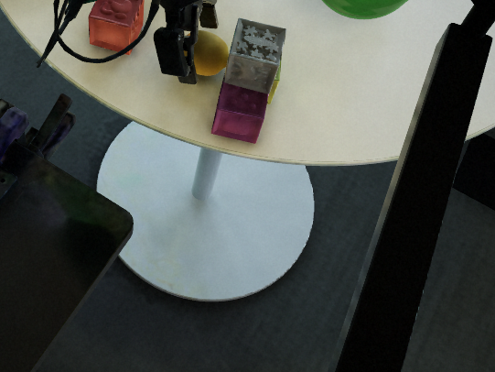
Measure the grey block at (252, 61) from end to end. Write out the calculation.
True span ≈ 7.6 cm
Endpoints: (246, 88), (263, 22)
Span in the image = √((263 − 246)² + (88 − 22)²) = 68 px
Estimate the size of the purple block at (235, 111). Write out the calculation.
True span ≈ 5.4 cm
Endpoints: (216, 107), (264, 119)
Span in the image = √((264 − 216)² + (119 − 107)²) = 49 px
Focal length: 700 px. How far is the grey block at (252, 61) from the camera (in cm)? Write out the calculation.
Depth = focal length × true span ÷ span in the image = 700 × 7.6 ÷ 68 = 78.2 cm
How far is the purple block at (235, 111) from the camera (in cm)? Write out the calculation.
Depth = focal length × true span ÷ span in the image = 700 × 5.4 ÷ 49 = 77.1 cm
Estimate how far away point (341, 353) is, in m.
0.298
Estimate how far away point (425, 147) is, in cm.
35.4
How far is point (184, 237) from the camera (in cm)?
184.9
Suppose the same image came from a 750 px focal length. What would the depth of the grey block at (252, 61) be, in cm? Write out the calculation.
Depth = focal length × true span ÷ span in the image = 750 × 7.6 ÷ 68 = 83.8 cm
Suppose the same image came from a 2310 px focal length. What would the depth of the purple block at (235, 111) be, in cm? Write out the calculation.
Depth = focal length × true span ÷ span in the image = 2310 × 5.4 ÷ 49 = 254.6 cm
